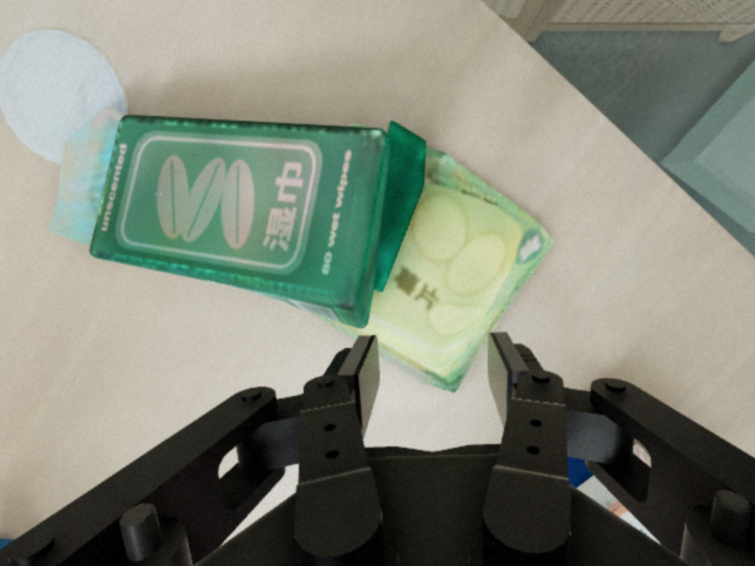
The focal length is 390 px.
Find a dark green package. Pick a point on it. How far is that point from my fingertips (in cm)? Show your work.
Where the fingertips would meet: pixel (433, 362), depth ≈ 15.1 cm
Dark green package: pixel (272, 225), depth ≈ 19.6 cm
Forward = object depth - fingertip depth = 19.6 - 15.1 = 4.5 cm
Right of the fingertips ≈ -8.1 cm
Down from the fingertips ≈ -5.9 cm
Straight-line distance = sqrt(forward^2 + right^2 + down^2) = sqrt(4.5^2 + (-8.1)^2 + (-5.9)^2) = 11.0 cm
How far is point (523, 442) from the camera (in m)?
0.07
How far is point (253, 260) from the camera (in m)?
0.20
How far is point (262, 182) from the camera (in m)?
0.20
